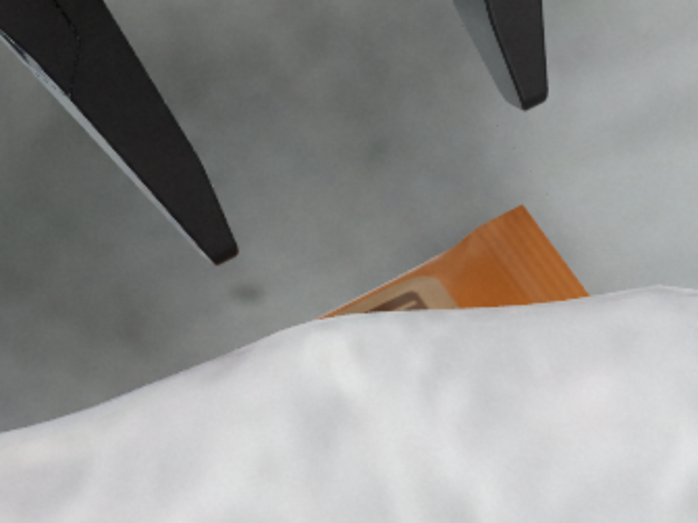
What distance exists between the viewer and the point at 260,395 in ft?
1.656

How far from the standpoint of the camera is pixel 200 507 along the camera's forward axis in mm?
497

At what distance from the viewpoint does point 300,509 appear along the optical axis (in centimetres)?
49.6

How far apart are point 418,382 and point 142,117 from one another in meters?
0.156

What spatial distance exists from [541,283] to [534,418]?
206mm

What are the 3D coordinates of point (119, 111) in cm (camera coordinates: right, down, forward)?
(-3.1, -2.0, 65.1)

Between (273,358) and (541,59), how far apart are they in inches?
6.65

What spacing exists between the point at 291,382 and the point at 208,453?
0.039ft

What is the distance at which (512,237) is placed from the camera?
2.335ft

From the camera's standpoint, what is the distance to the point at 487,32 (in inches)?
26.36

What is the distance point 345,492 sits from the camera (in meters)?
0.497

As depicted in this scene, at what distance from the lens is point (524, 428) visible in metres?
0.500

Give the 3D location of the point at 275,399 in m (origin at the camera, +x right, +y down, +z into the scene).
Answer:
(-0.008, 0.014, 0.504)

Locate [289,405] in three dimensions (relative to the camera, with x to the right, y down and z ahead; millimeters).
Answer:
(-6, 15, 503)

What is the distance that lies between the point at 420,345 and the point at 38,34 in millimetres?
150

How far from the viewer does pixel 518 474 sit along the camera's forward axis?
496mm

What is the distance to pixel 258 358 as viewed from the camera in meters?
0.509
